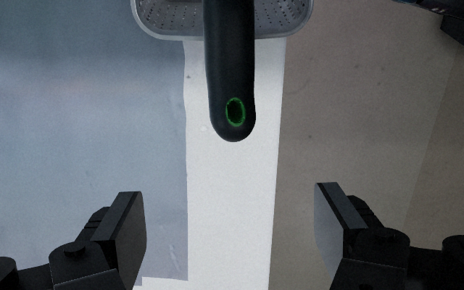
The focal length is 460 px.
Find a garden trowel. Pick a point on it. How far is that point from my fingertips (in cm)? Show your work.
Where the fingertips would meet: at (229, 216), depth ~ 15.4 cm
Garden trowel: at (225, 102), depth ~ 23.1 cm
Ahead = object depth - fingertip depth = 23.1 - 15.4 = 7.7 cm
Right of the fingertips ~ -0.3 cm
Down from the fingertips ~ -4.5 cm
Straight-line distance = sqrt(ahead**2 + right**2 + down**2) = sqrt(7.7**2 + (-0.3)**2 + (-4.5)**2) = 8.9 cm
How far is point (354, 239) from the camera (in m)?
0.119
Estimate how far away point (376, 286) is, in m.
0.083
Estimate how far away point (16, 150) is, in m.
0.361
